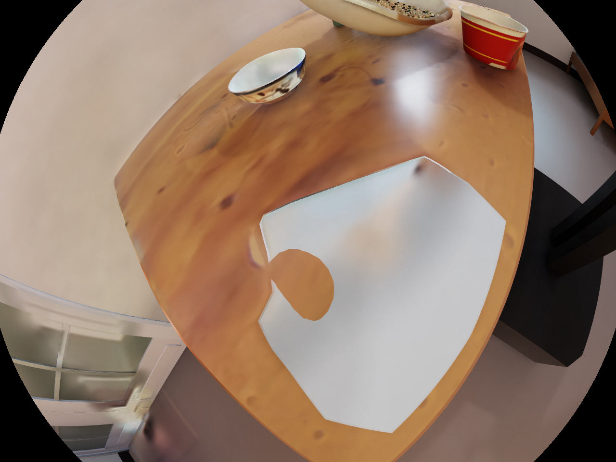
**Question:** Who's farther from the camera here, the round tapered container at (475, 46) or the flat white sheet at (396, 308)? Answer in a sentence.
**Answer:** Between the flat white sheet at (396, 308) and the round tapered container at (475, 46), the one that lies farther from the camera is the round tapered container.

**Question:** Estimate, in the real 3D scene, the distance from the flat white sheet at (396, 308) to the small white bowl at (279, 68). Answer in a sentence.
**Answer:** A straight line from the flat white sheet at (396, 308) to the small white bowl at (279, 68) would be 0.342 meters long.

**Question:** Nearer to camera: the small white bowl at (279, 68), or the spot at (232, 386)? Answer in a sentence.
**Answer:** Of the small white bowl at (279, 68) and the spot at (232, 386), the lower depth value goes to the spot at (232, 386).

**Question:** Assess if the spot at (286, 336) is at a larger distance from the camera than the spot at (367, 86).
**Answer:** no

**Question:** Which one's nearer, the spot at (248, 177) or the spot at (389, 345)? Answer in a sentence.
**Answer:** Between the spot at (389, 345) and the spot at (248, 177), the nearer to the camera turns out to be the spot at (389, 345).

**Question:** Distance of the spot at (310, 270) from the lens? Tell me briefly.
**Answer:** The scene depth at the spot at (310, 270) is 0.156 meters.

**Question:** Tell me how far it is between the spot at (310, 270) and the round tapered container at (475, 46). Answer in a sentence.
**Answer:** Measured point to point, the spot at (310, 270) and the round tapered container at (475, 46) are 0.388 meters apart.

